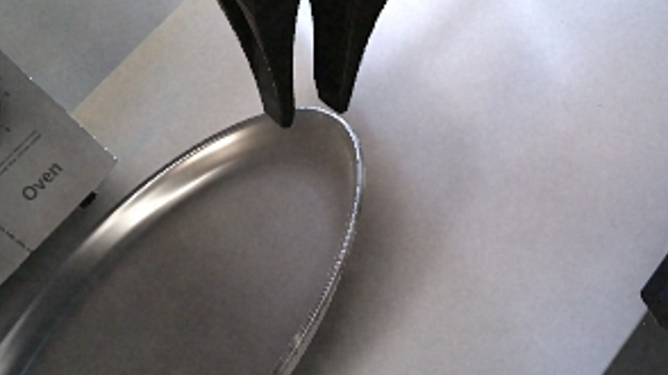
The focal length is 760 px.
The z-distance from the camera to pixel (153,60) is 0.76 meters.
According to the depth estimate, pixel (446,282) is 0.25 meters from the camera.
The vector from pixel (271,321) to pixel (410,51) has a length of 0.17 meters.
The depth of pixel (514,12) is 0.36 meters.
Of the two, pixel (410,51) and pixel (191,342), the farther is pixel (410,51).
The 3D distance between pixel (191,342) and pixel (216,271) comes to 0.04 meters.
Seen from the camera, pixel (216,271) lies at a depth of 0.36 meters.
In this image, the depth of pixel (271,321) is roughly 0.30 meters.
